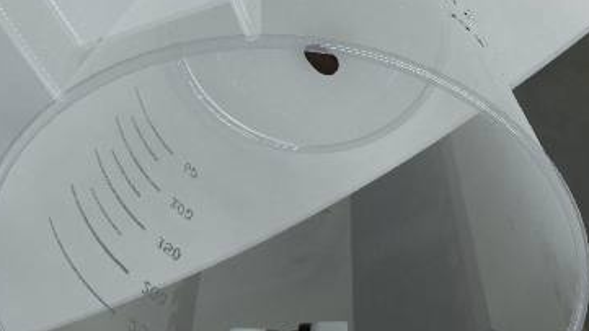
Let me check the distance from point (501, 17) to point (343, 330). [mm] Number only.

98

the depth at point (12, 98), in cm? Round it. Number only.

20

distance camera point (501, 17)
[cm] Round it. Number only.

18

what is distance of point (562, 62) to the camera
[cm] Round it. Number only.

99

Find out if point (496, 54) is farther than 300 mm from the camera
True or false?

False

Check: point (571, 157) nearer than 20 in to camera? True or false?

False

